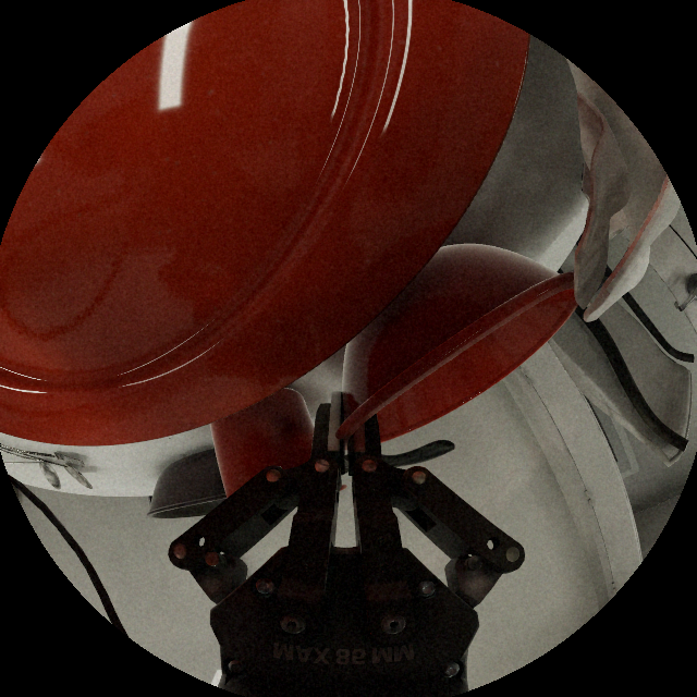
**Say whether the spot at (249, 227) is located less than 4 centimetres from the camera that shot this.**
No

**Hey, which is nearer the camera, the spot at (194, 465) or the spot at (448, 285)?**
The spot at (448, 285)

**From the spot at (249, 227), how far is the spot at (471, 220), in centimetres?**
11.2 centimetres

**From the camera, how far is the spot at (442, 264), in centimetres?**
8.9 centimetres

